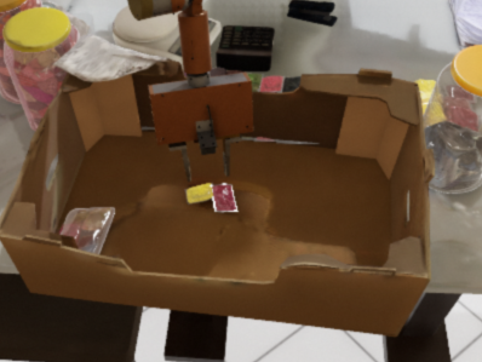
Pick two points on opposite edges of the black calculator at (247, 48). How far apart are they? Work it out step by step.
True span: about 11.7 cm
Edge pixels: (218, 47), (272, 49)
Span in the image = sqrt((272 - 218)^2 + (49 - 47)^2) = 54 px
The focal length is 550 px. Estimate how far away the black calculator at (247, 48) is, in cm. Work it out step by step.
Distance = focal length * true span / span in the image = 550 * 11.7 / 54 = 119.2 cm
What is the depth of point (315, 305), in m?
0.791
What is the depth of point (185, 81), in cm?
85.9
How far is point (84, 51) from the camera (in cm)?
94.8
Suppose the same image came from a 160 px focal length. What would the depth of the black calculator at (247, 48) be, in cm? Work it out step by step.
Distance = focal length * true span / span in the image = 160 * 11.7 / 54 = 34.7 cm
